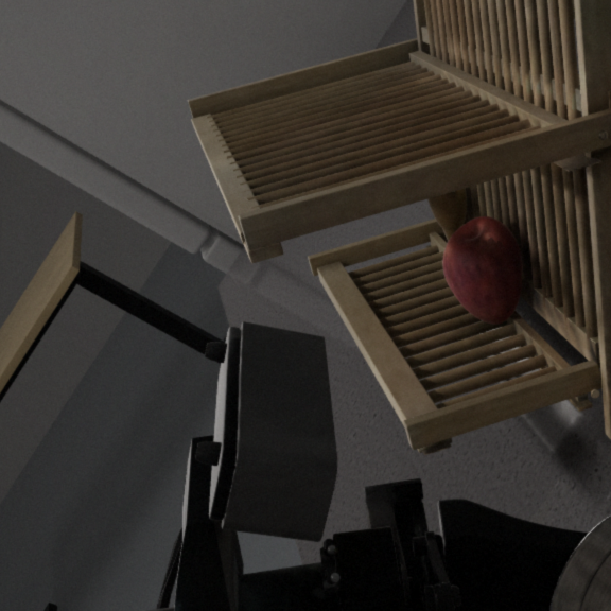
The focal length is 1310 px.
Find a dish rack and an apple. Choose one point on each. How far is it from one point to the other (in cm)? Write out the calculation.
Dish rack: at (294, 139), depth: about 89.6 cm
Apple: at (495, 257), depth: about 87.7 cm
Offset across the image: about 16.0 cm
Depth offset = 89.6 - 87.7 = 1.9 cm
Total distance = sqrt(offset across the image^2 + depth offset^2) = sqrt(16.0^2 + 1.9^2) = 16.1 cm
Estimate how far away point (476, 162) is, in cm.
70.2
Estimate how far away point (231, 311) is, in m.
1.768
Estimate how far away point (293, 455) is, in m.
0.284
